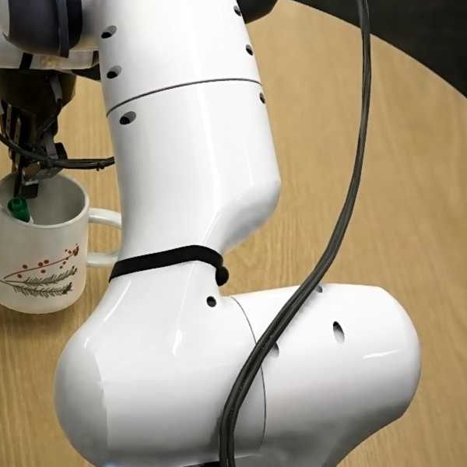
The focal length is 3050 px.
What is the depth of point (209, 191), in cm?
205.1
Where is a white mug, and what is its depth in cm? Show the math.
Position in the image: (12, 255)
Endpoints: (42, 314), (63, 173)
Size in pixels = √((63 - 42)² + (314 - 173)²) = 143 px
Physical size ≈ 13.3 cm
Depth = focal length · physical size / size in pixels = 3050 · 13.3 / 143 = 283.7 cm
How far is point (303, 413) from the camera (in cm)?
204.4
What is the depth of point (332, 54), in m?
3.218
